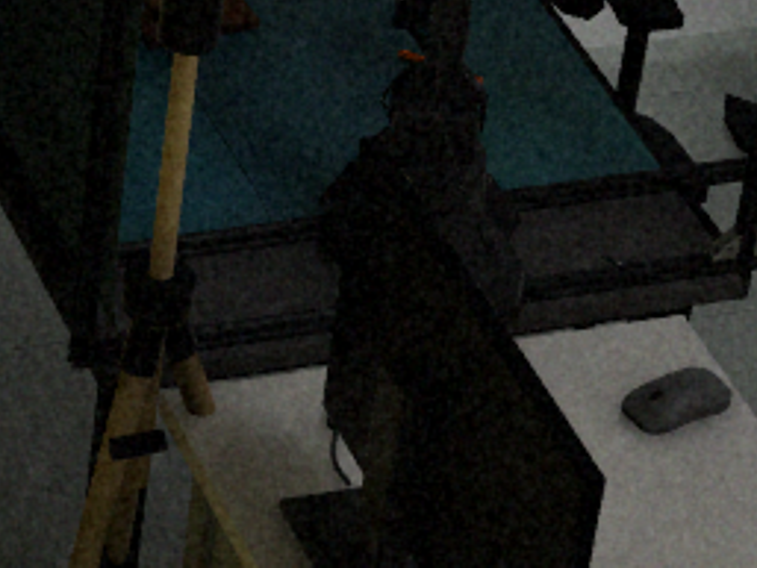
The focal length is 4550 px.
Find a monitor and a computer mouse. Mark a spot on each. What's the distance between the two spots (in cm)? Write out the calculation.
Monitor: at (413, 313), depth ≈ 433.2 cm
Computer mouse: at (643, 404), depth ≈ 470.3 cm
Offset in the image plane ≈ 28.4 cm
Depth offset = 470.3 - 433.2 = 37.1 cm
Total distance = √(offset in the image plane² + depth offset²) = √(28.4² + 37.1²) = 46.7 cm
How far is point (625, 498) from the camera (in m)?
4.61
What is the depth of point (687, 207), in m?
5.05
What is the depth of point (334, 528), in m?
4.51
